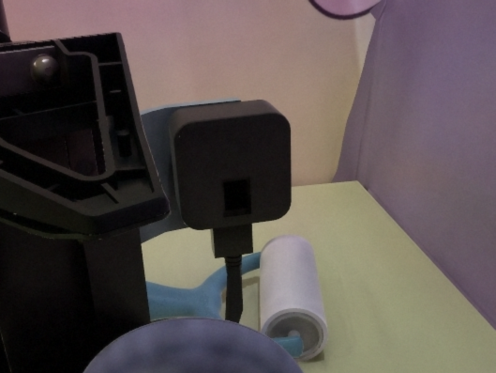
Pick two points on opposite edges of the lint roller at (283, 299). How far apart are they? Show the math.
Actual size ≈ 4.5 cm
Endpoints: (259, 304), (321, 292)
Size in pixels = √((321 - 259)² + (304 - 292)²) = 63 px
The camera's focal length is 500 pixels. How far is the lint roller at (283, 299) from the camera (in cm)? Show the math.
Distance from the camera = focal length · actual size / size in pixels = 500 · 4.5 / 63 = 35.7 cm
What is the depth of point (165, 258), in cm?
49.4
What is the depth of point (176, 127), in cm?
17.4
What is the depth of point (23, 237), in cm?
15.4
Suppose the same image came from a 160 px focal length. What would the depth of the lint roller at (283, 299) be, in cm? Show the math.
Distance from the camera = focal length · actual size / size in pixels = 160 · 4.5 / 63 = 11.4 cm
